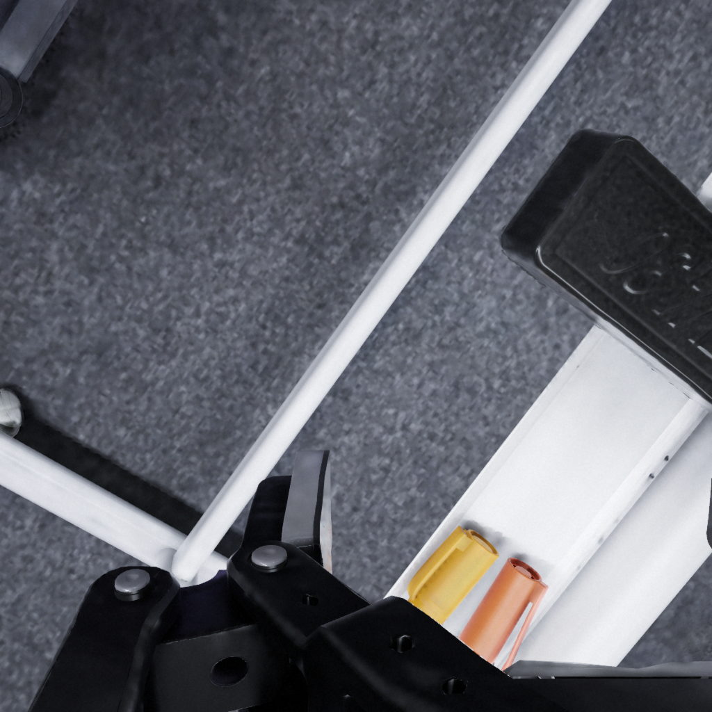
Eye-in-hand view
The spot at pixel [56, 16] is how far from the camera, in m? That's 0.868 m.
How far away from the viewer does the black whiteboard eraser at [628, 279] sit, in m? Maybe 0.261 m.
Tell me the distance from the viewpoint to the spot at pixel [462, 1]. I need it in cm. Roughly 100.3 cm.
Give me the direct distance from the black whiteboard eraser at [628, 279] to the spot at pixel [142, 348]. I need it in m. Just about 0.881 m.
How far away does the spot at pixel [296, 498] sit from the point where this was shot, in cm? The depth is 13.4 cm.
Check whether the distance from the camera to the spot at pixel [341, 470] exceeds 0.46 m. Yep
